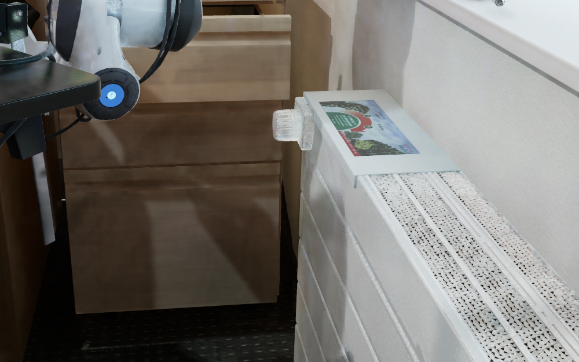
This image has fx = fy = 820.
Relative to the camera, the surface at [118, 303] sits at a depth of 1.54 metres.
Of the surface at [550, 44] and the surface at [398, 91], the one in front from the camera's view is the surface at [550, 44].
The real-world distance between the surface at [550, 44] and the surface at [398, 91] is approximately 0.41 metres.
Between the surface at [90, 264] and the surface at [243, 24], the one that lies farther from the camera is the surface at [90, 264].
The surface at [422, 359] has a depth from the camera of 0.66 metres.
